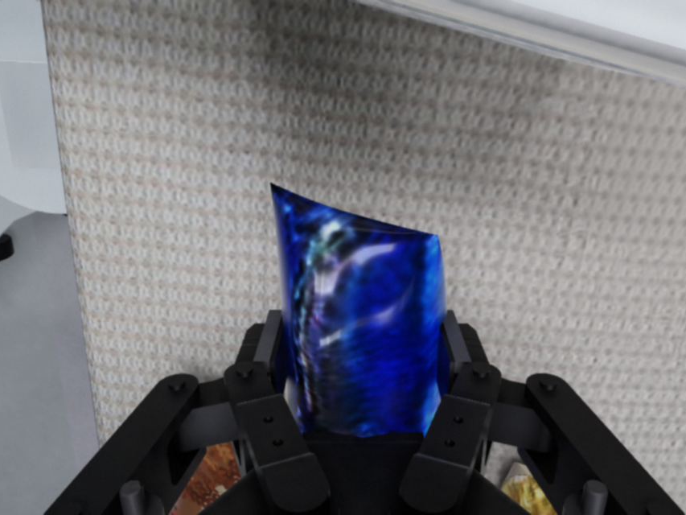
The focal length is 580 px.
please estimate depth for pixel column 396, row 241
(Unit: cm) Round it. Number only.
18
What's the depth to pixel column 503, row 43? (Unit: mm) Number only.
264
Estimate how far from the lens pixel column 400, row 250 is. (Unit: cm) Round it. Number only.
18
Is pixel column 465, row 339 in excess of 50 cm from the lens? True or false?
false
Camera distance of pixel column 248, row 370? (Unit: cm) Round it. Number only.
17
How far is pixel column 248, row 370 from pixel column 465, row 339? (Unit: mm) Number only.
75
